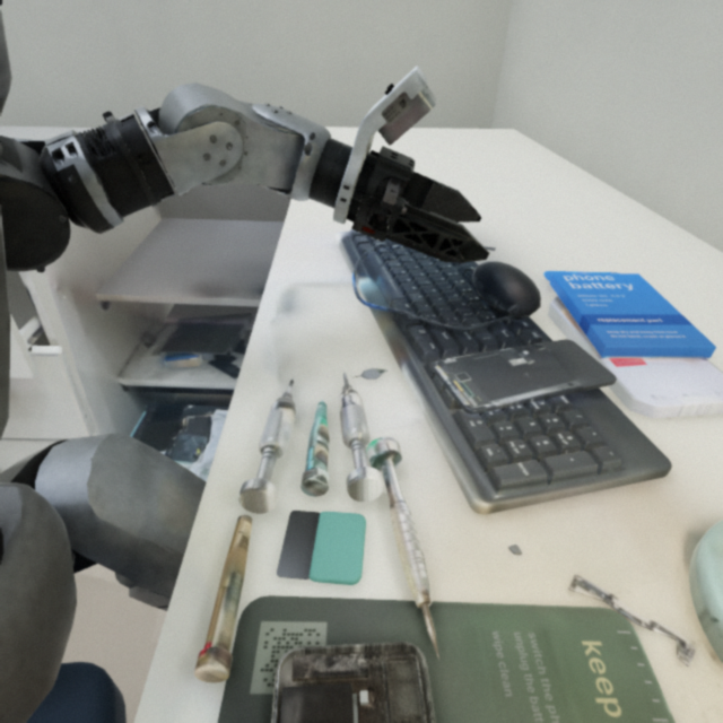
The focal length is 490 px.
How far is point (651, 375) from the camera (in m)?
0.410
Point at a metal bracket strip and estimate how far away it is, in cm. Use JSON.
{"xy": [586, 585], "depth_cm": 27.3}
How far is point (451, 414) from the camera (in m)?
0.369
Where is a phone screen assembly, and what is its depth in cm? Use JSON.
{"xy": [476, 375], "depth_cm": 38.7}
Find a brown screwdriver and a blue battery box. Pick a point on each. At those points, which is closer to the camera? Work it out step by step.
Brown screwdriver: at (226, 615), depth ≈ 24.5 cm
Blue battery box: at (607, 314), depth ≈ 46.3 cm
Compare the depths: 24.5 < 46.3
Closer: brown screwdriver
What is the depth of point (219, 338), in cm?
126.5
